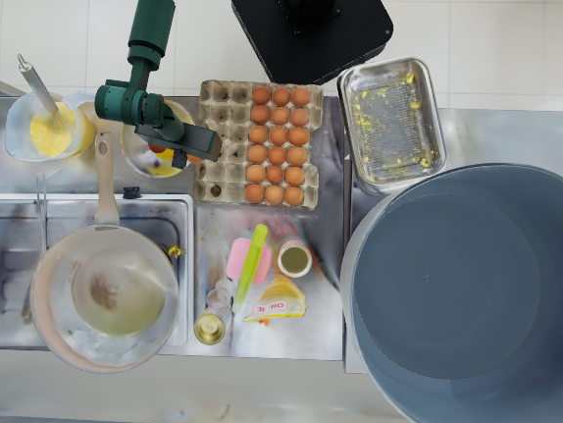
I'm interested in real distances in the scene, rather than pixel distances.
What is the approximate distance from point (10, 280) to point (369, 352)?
825 millimetres

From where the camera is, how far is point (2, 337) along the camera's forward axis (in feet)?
3.394

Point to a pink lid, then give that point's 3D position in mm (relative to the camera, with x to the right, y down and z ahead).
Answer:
(238, 256), at (-101, 106, 1080)

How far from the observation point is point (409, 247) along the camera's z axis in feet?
3.744

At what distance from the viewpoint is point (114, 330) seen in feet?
3.296

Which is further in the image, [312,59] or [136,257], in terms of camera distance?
[312,59]

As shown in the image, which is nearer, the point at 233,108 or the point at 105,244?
the point at 105,244

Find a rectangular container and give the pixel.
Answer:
(392,102)

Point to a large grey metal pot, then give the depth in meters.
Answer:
[450,303], 1.139 meters

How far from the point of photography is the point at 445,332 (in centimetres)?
113.9

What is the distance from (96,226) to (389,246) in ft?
2.239

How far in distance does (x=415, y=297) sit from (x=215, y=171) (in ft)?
1.920

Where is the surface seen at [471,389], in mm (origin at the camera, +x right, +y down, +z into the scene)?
(402, 376, 992)

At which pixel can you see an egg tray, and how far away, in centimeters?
(233, 100), 110.3 centimeters

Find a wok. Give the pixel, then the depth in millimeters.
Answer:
(86, 288), 1006 millimeters

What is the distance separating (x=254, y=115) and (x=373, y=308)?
55.2 cm

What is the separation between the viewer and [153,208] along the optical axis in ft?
3.420

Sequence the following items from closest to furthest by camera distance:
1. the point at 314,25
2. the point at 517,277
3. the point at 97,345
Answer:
1. the point at 97,345
2. the point at 517,277
3. the point at 314,25

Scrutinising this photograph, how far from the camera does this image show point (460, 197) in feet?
3.351

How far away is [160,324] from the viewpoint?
99.0 cm

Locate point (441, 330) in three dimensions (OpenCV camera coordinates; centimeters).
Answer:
(39.1, 29.0, 113.9)

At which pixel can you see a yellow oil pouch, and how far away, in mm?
(289, 296), 983 mm

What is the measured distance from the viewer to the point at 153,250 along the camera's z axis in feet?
3.232
